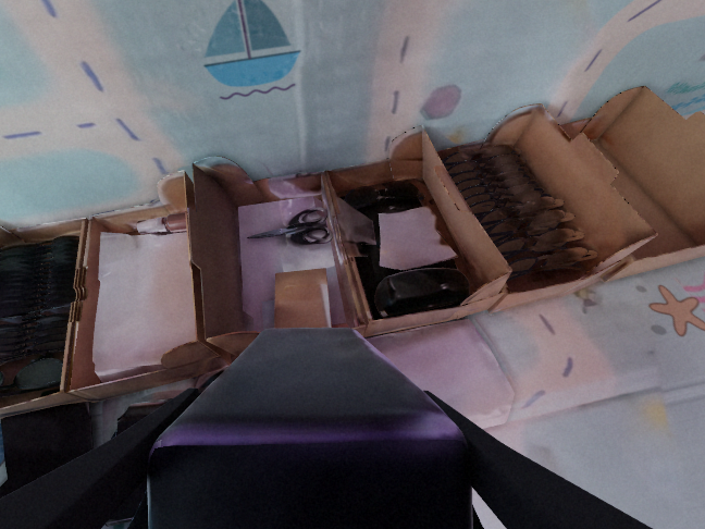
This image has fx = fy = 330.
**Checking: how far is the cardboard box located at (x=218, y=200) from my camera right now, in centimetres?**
46.4

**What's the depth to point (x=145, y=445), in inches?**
2.5

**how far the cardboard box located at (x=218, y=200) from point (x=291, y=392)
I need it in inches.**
17.0

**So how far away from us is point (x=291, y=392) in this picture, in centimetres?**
9.4

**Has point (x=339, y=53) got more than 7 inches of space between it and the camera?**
Yes

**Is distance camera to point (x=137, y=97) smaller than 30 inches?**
Yes

